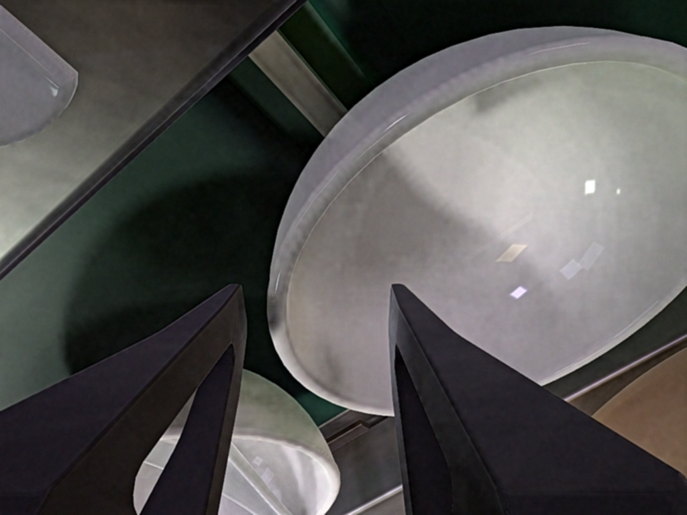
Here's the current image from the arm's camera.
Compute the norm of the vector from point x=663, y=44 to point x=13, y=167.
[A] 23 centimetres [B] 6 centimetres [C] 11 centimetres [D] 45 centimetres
[C]

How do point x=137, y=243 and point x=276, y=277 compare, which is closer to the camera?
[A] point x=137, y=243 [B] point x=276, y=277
[B]

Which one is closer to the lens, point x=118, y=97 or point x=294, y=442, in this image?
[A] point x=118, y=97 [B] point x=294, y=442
[A]

